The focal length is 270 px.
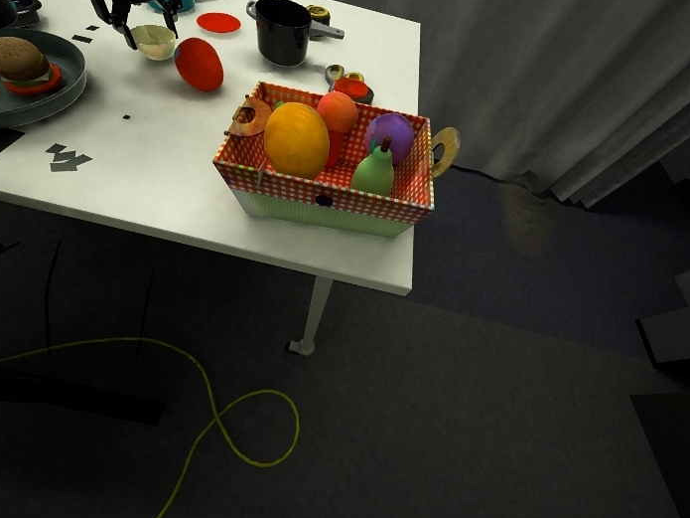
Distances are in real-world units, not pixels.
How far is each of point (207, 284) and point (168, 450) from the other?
559 millimetres

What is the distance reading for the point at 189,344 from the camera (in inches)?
39.11

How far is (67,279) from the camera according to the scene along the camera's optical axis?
3.340 ft

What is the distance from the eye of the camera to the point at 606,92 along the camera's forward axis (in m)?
1.279

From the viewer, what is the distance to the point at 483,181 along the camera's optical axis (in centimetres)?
173.8

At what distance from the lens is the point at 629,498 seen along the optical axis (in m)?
1.029

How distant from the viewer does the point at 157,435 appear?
33.66 inches

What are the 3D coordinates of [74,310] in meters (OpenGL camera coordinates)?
(-1.005, -0.190, -0.974)

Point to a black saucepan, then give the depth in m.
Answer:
(287,22), 0.592 m

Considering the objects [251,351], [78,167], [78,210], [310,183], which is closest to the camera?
[310,183]

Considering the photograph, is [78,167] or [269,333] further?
[269,333]

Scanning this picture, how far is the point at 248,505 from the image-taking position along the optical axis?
82.2 cm

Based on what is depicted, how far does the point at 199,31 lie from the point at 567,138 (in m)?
1.754

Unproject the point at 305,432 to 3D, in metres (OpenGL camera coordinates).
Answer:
(-0.137, -0.587, -0.935)

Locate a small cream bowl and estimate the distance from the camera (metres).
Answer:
(155,36), 0.527 metres

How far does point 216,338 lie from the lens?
1021 mm

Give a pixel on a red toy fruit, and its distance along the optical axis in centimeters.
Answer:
[197, 71], 45.8 centimeters

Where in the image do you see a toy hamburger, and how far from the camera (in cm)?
(20,70), 38.4 cm

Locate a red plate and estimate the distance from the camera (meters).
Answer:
(218, 21), 0.632 meters

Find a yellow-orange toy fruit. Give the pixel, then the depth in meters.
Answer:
[303,138], 0.302 meters

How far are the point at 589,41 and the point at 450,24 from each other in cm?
56.3

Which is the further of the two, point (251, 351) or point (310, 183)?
point (251, 351)

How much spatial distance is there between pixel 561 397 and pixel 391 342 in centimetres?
72.3
